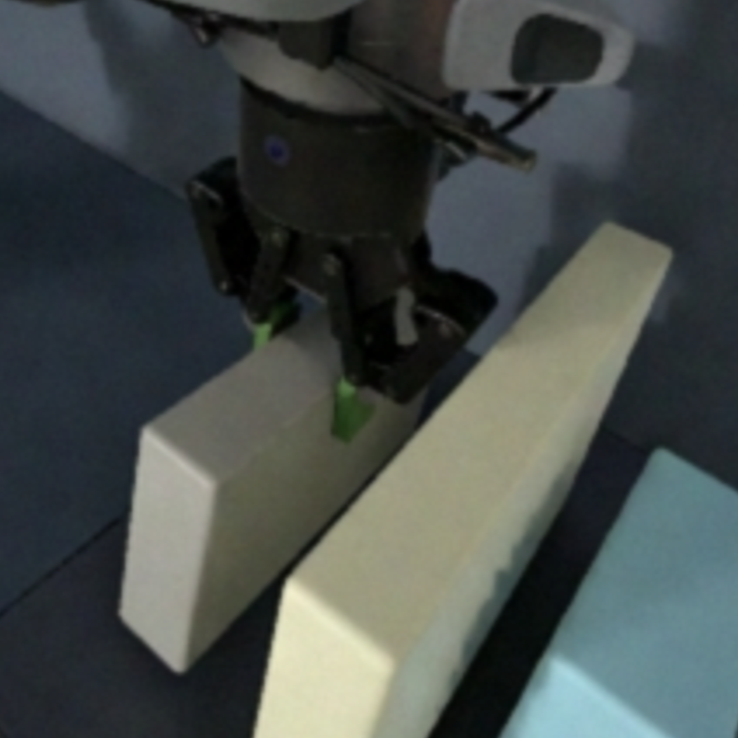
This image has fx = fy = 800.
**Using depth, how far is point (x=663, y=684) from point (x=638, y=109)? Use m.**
approximately 0.288 m

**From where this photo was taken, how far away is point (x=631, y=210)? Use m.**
approximately 0.473 m

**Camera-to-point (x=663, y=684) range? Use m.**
approximately 0.288 m

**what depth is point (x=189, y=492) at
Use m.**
approximately 0.310 m

